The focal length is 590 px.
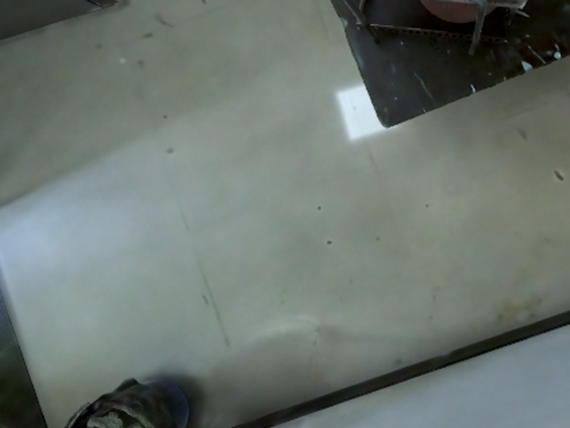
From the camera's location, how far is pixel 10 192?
1989 millimetres

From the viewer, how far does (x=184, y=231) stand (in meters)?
1.859

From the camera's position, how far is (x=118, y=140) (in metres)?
1.886

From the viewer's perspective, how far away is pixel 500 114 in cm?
158.3

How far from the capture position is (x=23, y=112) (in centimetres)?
195.5

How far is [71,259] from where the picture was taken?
1958 mm

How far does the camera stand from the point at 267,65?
5.734 ft

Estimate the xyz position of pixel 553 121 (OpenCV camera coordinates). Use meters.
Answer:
(0.773, -0.267, 1.545)

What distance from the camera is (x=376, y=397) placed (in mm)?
1611

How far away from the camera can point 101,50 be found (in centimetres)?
187.5

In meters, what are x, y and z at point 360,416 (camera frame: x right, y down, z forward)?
(0.207, 0.508, 1.533)
